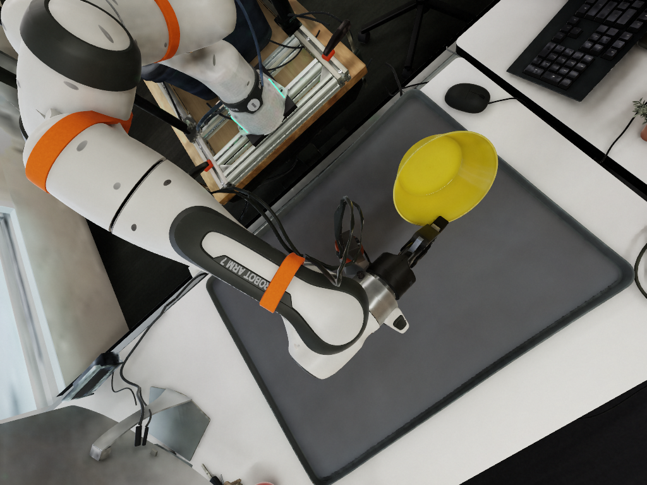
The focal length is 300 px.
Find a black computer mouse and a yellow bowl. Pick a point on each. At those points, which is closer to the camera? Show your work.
Black computer mouse: at (467, 102), depth ≈ 69.9 cm
Yellow bowl: at (422, 194), depth ≈ 58.3 cm
Compare the depths: 58.3 < 69.9
Closer: yellow bowl
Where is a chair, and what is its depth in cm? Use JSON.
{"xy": [450, 10], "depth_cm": 143.2}
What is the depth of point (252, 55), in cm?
98.9
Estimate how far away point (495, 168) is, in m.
0.497
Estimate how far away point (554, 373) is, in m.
0.590
